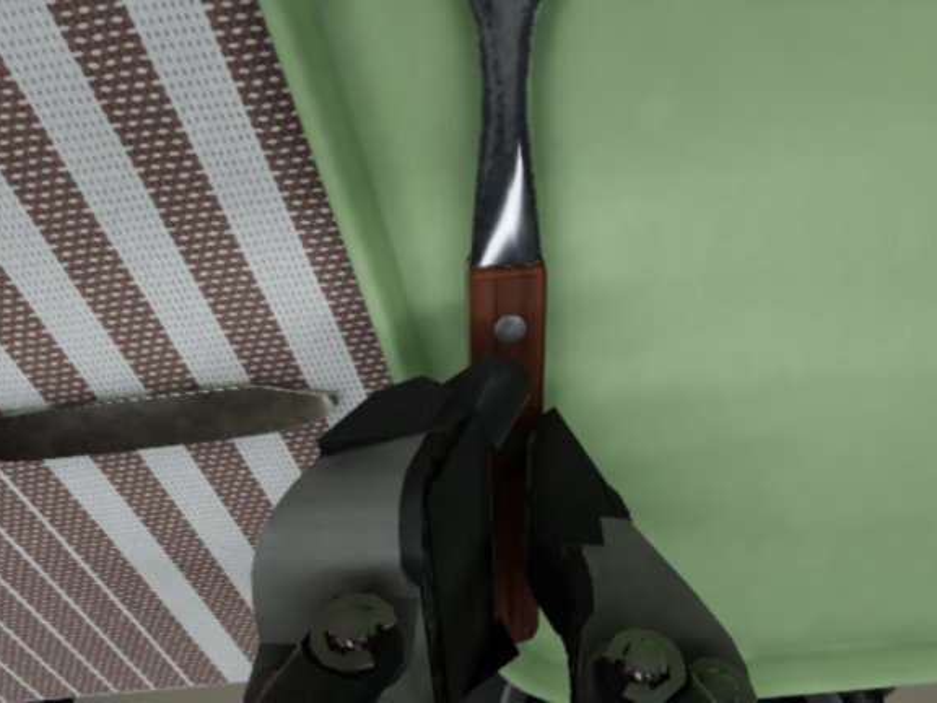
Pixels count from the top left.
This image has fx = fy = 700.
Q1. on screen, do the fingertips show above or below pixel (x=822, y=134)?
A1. below

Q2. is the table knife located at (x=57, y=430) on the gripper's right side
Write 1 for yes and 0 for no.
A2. 0

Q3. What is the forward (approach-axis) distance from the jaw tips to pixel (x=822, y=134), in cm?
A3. ~1.5cm

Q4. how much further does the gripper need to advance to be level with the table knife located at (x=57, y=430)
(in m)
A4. ~0.016m

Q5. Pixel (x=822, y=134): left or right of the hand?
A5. right

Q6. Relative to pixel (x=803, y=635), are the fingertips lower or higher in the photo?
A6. higher

